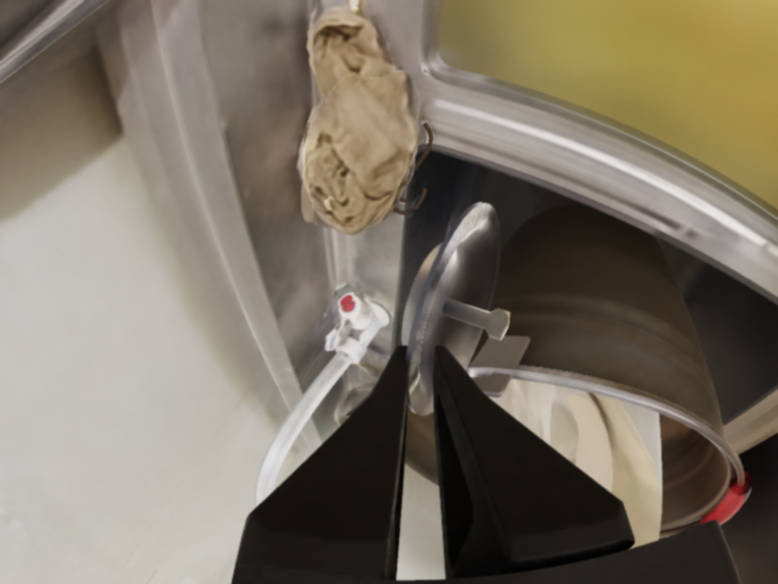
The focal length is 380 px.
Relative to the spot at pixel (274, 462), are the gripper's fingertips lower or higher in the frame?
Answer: Higher.
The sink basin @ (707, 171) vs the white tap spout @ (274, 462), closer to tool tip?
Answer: The sink basin.
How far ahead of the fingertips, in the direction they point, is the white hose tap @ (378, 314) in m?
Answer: 0.252 m.
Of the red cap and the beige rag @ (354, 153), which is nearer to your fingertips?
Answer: The beige rag.
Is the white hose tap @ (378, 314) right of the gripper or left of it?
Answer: Left.
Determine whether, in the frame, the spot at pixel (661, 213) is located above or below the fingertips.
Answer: Above.
